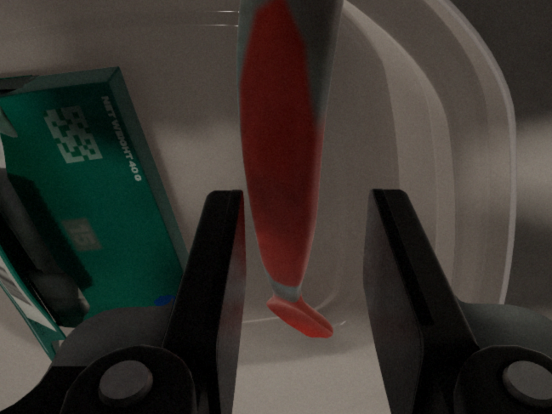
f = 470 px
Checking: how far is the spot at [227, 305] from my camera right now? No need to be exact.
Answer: 6 cm
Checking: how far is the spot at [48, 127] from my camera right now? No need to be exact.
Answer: 11 cm
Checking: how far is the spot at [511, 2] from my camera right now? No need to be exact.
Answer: 11 cm
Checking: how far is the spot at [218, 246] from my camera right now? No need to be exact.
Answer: 7 cm
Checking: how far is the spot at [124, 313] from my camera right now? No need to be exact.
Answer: 6 cm
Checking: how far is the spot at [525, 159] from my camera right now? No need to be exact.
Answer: 13 cm
